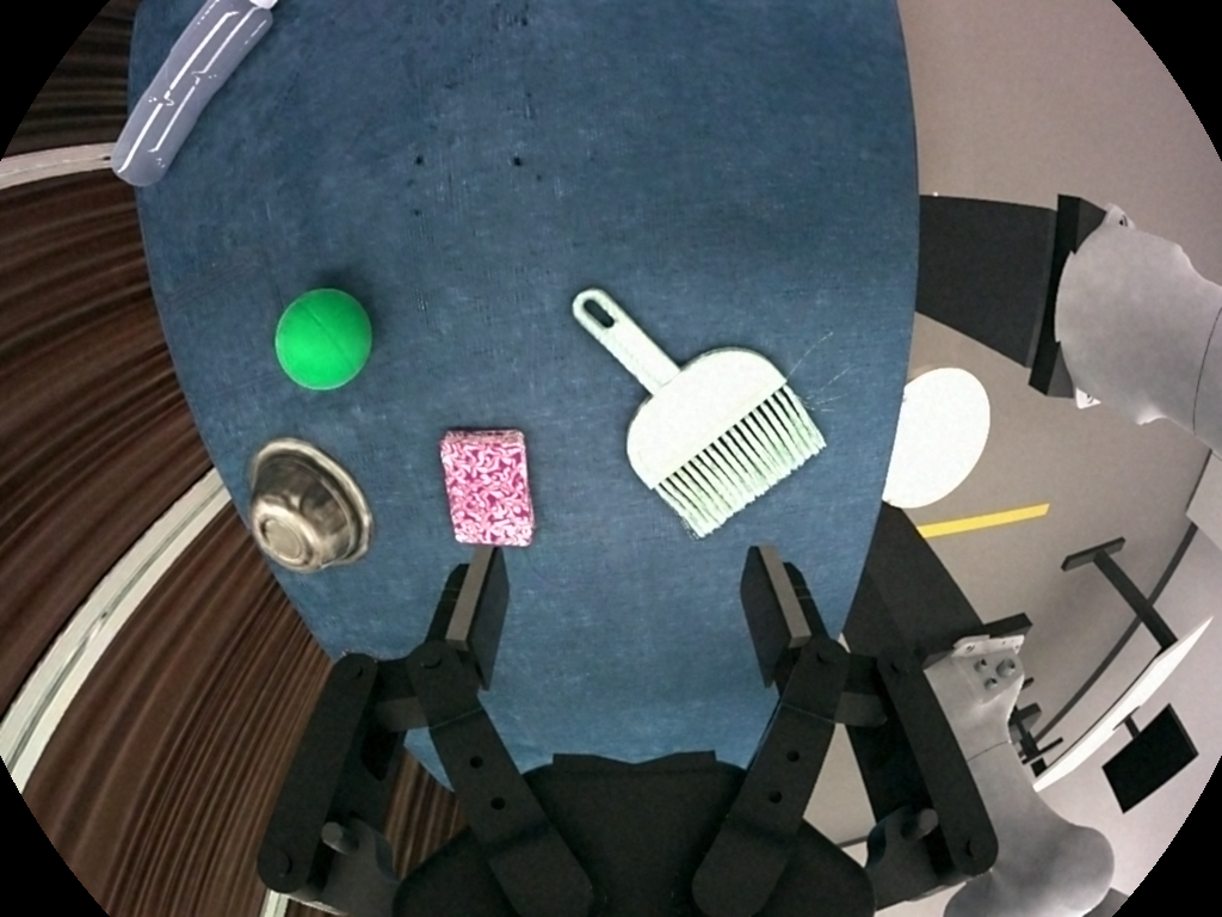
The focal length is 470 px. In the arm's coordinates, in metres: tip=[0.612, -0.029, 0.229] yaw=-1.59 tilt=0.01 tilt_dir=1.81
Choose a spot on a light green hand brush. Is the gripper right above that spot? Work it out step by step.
Light green hand brush: at (687, 416)
Where the gripper would land: (620, 367)
Error right in the image ≈ 0.045 m
Error up in the image ≈ -0.029 m
Image right, in the arm's axes = (cos(yaw), sin(yaw)) = (cos(-1.59), sin(-1.59)) = (-0.019, -1.000)
Image up, in the arm's axes = (-sin(yaw), cos(yaw)) = (1.000, -0.019)
Move = error right × image right + error up × image up = 0.045 × (-0.019, -1.000) + (-0.029) × (1.000, -0.019) = (-0.030, -0.044) m
New position = tip + move = (0.612, -0.029) + (-0.030, -0.044) = (0.582, -0.073) m
Distance to move = √((-0.030)² + (-0.044)²) = 0.053 m
Lined up (within 0.02 m)? 0.053 ≥ 0.02, so no
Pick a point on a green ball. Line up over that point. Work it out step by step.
Green ball: at (333, 346)
Where the gripper would land: (620, 367)
Error right in the image ≈ -0.165 m
Error up in the image ≈ 0.038 m
Image right, in the arm's axes = (cos(yaw), sin(yaw)) = (cos(-1.59), sin(-1.59)) = (-0.019, -1.000)
Image up, in the arm's axes = (-sin(yaw), cos(yaw)) = (1.000, -0.019)
Move = error right × image right + error up × image up = -0.165 × (-0.019, -1.000) + 0.038 × (1.000, -0.019) = (0.041, 0.164) m
New position = tip + move = (0.612, -0.029) + (0.041, 0.164) = (0.653, 0.135) m
Distance to move = √(0.041² + 0.164²) = 0.169 m
Already lined up (within 0.02 m)? 0.169 ≥ 0.02, so no
